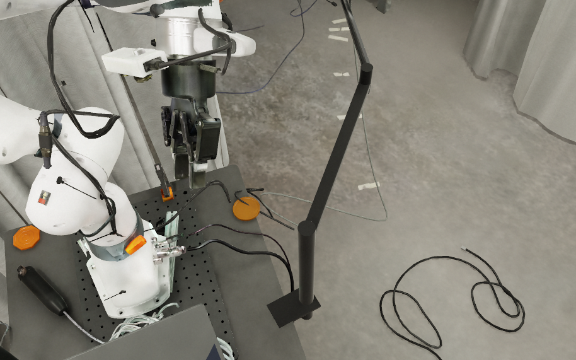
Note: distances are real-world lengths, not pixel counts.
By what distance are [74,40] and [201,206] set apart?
0.531 meters

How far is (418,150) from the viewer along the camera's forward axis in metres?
2.546

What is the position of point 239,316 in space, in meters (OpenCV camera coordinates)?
(-0.106, 0.301, 1.245)

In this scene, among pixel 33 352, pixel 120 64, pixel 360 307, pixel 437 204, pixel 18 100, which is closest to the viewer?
pixel 120 64

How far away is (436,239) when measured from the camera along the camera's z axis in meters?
2.296

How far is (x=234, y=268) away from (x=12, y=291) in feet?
1.703

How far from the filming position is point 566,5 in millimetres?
2150

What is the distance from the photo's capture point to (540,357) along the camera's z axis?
2.026 m

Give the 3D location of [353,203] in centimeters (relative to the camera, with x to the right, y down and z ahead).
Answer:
(27.6, 9.9, 239.9)

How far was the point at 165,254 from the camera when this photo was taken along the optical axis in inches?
47.78

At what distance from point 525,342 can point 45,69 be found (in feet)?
6.047

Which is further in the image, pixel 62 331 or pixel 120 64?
pixel 62 331

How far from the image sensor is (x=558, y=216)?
2.343 m

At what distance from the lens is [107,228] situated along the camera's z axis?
3.576ft

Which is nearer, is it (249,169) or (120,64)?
(120,64)

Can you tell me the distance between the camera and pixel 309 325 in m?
2.106

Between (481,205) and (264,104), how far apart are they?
1.088m
